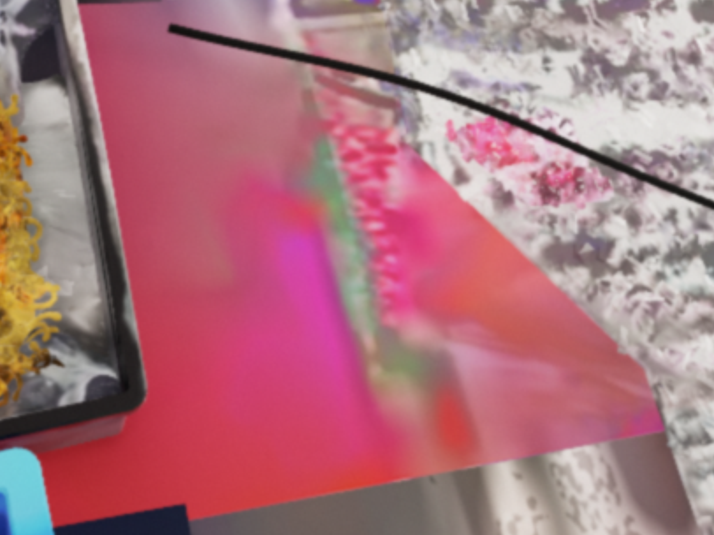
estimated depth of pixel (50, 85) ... 99cm
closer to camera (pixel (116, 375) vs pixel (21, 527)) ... pixel (21, 527)
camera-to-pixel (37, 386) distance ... 86cm
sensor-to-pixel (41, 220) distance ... 93cm
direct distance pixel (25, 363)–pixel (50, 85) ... 24cm
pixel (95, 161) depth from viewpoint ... 91cm
